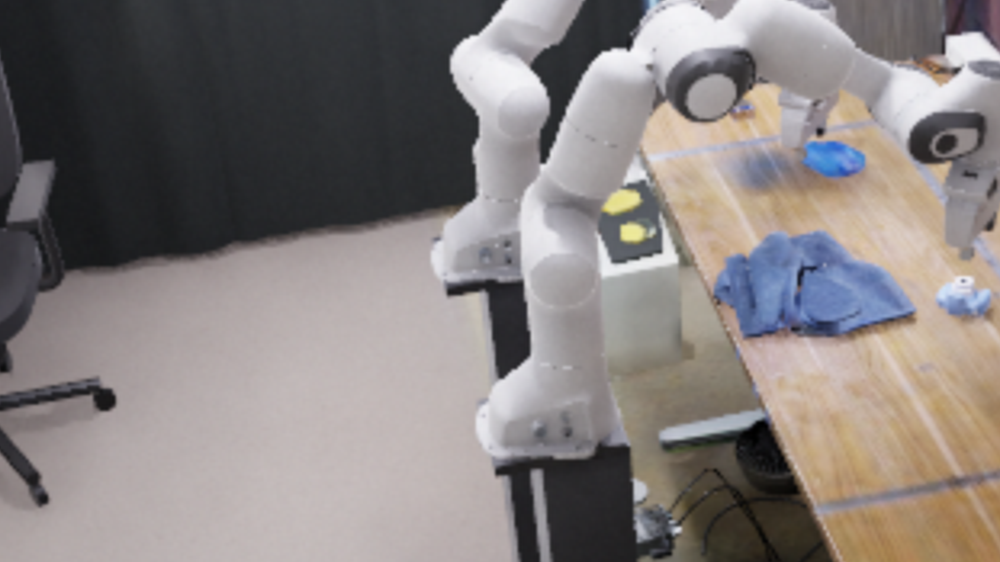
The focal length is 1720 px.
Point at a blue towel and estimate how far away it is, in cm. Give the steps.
Position in the image: (776, 268)
Edges: (714, 287), (896, 280)
Span in pixels = sqrt((896 - 714)^2 + (287 - 280)^2) = 182 px
Physical span ≈ 29.8 cm
Distance from the camera = focal length * physical span / span in pixels = 1720 * 29.8 / 182 = 281.6 cm
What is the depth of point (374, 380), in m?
4.300
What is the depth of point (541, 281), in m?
2.382
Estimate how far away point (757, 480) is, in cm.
376.3
